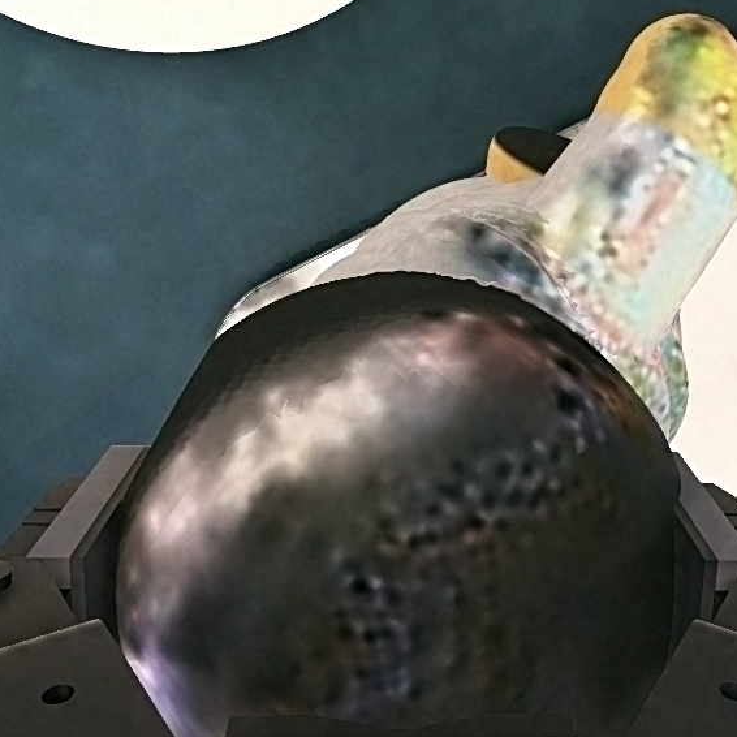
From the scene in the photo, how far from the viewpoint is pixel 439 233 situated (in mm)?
148

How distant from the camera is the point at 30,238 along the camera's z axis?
31.9 centimetres

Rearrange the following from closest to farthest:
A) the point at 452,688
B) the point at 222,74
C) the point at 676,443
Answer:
the point at 452,688, the point at 222,74, the point at 676,443

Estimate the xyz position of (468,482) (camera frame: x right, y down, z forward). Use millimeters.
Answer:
(12, 13, 111)

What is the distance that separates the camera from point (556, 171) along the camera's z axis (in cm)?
15.7

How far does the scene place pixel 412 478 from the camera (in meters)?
0.111

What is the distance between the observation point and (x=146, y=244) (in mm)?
318

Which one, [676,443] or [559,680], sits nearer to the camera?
[559,680]

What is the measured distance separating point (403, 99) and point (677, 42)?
0.160 metres

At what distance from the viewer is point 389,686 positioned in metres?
0.111

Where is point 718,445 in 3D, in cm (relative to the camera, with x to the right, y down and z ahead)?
(12.4, 2.7, 32.1)

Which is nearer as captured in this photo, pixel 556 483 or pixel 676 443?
pixel 556 483

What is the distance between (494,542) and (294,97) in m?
0.224

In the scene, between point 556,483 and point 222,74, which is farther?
point 222,74

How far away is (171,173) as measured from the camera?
12.23 inches

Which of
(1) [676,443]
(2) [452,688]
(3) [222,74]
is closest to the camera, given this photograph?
(2) [452,688]

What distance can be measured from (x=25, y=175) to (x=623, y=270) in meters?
0.232

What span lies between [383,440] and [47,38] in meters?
0.244

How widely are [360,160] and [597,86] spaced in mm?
84

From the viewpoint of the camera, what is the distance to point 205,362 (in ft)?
0.430

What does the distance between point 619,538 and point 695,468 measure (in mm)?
225

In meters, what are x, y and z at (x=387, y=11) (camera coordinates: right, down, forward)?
(0.006, -0.117, 0.292)

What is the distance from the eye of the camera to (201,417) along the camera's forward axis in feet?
0.403
